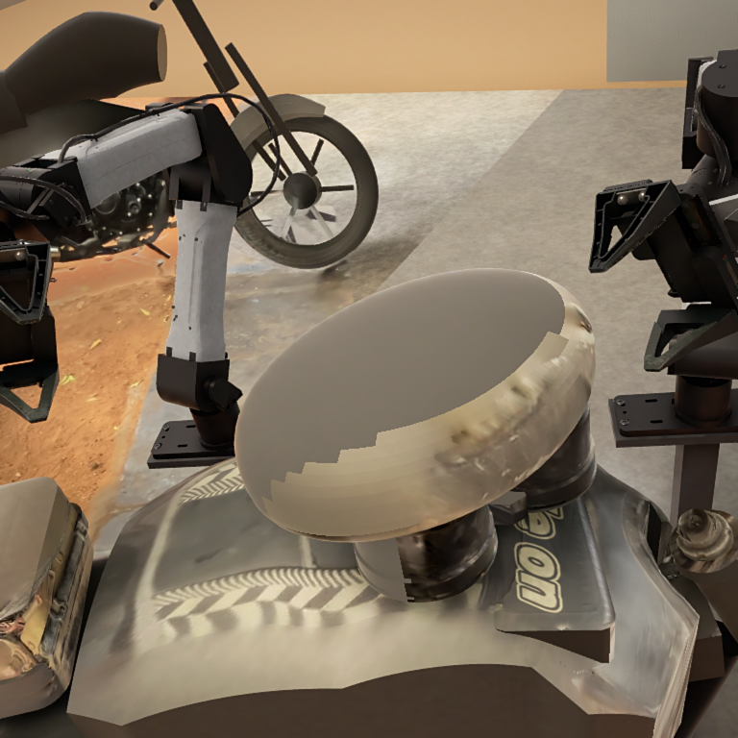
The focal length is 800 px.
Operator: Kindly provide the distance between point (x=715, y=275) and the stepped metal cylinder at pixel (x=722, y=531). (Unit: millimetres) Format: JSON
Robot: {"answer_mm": 199}
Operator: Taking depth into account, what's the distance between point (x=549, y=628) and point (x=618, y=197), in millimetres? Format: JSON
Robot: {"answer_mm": 325}
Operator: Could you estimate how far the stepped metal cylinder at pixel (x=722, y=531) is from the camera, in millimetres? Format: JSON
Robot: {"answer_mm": 613}
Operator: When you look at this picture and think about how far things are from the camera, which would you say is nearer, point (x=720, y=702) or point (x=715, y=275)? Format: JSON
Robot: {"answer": "point (x=715, y=275)"}
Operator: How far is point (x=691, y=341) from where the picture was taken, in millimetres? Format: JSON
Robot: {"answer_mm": 624}
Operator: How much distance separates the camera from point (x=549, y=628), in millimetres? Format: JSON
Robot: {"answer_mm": 537}
